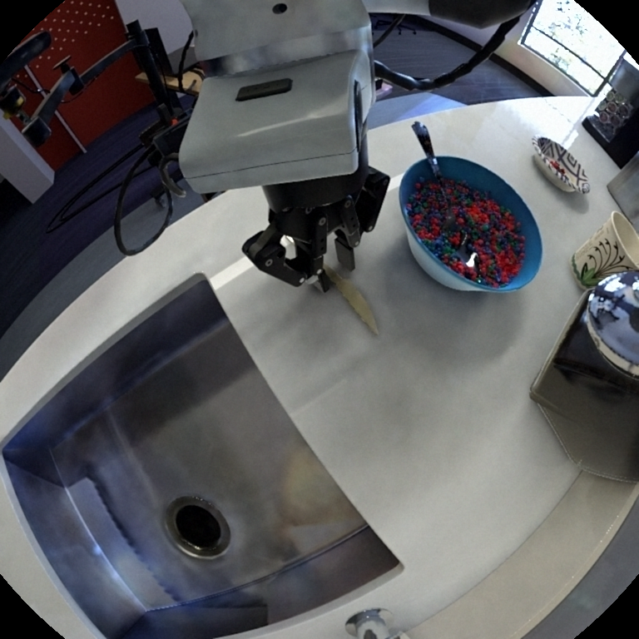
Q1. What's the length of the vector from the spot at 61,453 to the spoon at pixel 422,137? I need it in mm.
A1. 815 mm

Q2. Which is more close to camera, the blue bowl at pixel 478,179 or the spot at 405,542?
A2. the spot at 405,542

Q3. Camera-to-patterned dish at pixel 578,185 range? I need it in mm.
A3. 340 mm

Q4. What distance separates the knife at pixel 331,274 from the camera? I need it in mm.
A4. 288 mm

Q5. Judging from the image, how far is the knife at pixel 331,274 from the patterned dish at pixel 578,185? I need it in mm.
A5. 548 mm

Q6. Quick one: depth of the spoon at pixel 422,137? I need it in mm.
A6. 258 mm

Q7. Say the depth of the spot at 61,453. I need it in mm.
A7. 360 mm

